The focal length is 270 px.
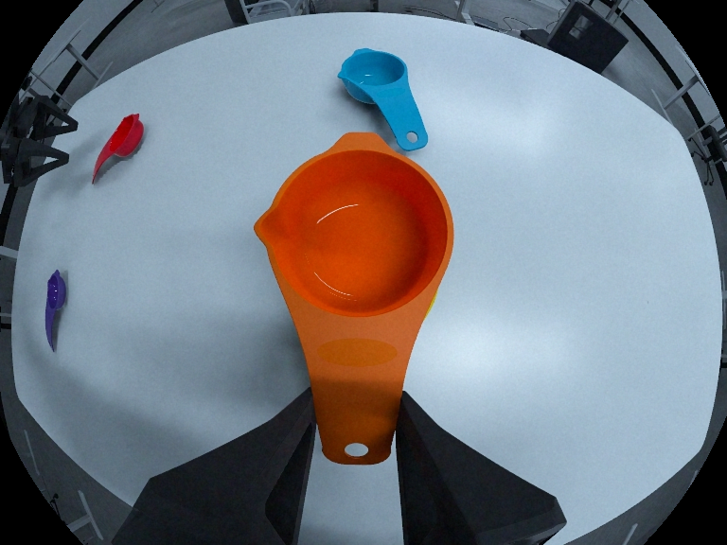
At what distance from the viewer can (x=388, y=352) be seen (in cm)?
9.1

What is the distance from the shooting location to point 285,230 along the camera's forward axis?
4.45 inches

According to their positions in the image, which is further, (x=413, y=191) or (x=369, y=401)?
(x=413, y=191)

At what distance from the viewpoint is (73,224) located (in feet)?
0.766

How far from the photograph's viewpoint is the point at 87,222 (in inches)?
9.13

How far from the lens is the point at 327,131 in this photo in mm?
236

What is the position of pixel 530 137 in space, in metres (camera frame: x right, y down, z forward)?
(0.186, -0.151, 0.234)

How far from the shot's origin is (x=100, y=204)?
0.235m

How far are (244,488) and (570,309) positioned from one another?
276 mm

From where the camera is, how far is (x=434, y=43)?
0.860ft

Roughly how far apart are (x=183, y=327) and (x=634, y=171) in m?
0.598

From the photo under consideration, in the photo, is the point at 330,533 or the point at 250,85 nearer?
the point at 330,533

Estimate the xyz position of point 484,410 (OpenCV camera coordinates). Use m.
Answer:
(0.102, 0.116, 0.191)

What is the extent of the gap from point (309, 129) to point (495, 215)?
0.643 feet

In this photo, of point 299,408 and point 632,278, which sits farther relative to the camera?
point 632,278

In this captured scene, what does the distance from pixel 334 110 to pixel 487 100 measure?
0.576 ft

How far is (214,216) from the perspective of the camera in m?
0.224
